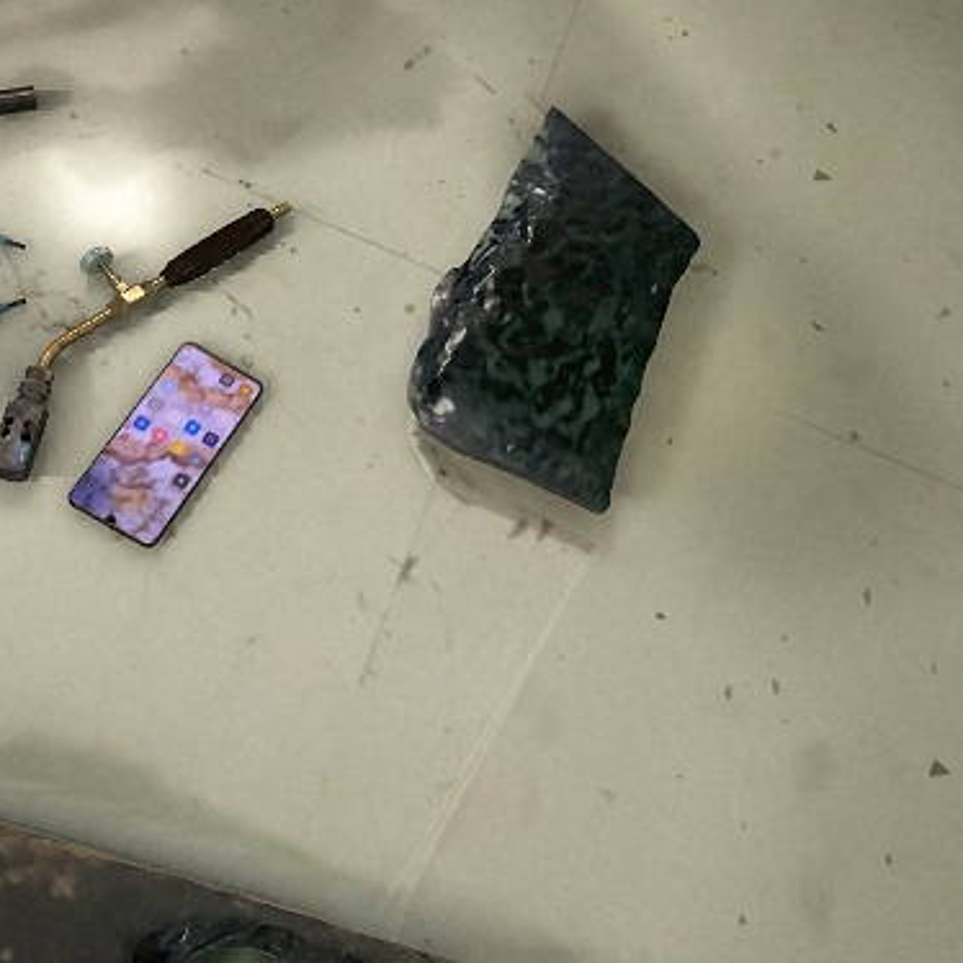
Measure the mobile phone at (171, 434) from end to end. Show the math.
Real size ≈ 16.4 cm
Endpoints: (106, 527), (224, 360)
Size in the image = √((224 - 106)² + (527 - 360)²) = 204 px
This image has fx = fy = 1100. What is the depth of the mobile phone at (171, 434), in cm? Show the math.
Depth = focal length · real size / size in the image = 1100 · 16.4 / 204 = 88.4 cm
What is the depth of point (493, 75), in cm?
109.4
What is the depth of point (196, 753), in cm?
80.4
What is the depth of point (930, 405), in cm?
110.7
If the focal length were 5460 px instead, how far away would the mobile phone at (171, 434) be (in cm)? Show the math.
Depth = focal length · real size / size in the image = 5460 · 16.4 / 204 = 438.9 cm
